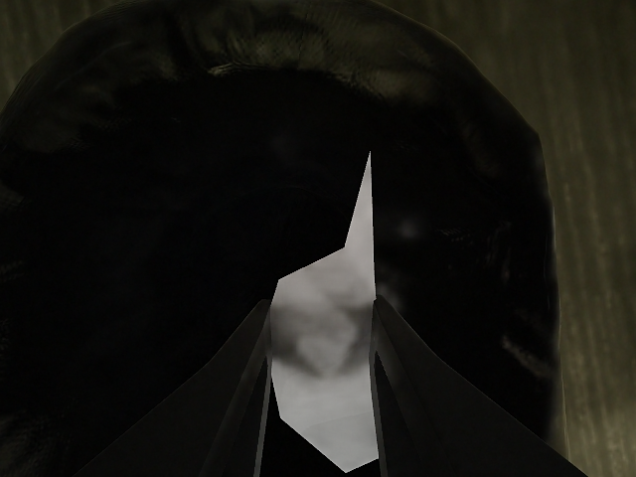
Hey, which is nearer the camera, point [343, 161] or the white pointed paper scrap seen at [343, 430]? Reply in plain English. The white pointed paper scrap seen at [343, 430], by the look of it.
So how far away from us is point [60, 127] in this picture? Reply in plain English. 147 mm, roughly.
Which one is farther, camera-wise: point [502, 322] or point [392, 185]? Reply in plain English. I think point [392, 185].
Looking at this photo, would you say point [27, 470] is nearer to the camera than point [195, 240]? Yes
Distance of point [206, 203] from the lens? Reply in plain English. Depth: 281 mm.
